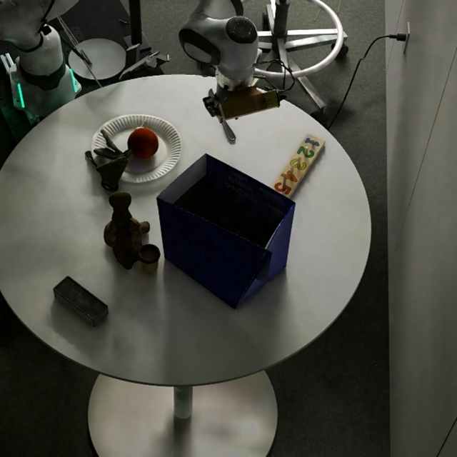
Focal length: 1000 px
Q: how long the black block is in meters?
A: I'd say 0.13 metres.
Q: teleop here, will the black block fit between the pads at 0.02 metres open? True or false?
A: false
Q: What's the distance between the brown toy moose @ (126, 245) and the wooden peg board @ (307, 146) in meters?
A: It's about 0.55 metres.
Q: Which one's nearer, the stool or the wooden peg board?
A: It's the wooden peg board.
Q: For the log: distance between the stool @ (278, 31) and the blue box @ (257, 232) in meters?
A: Estimated: 1.82 metres.
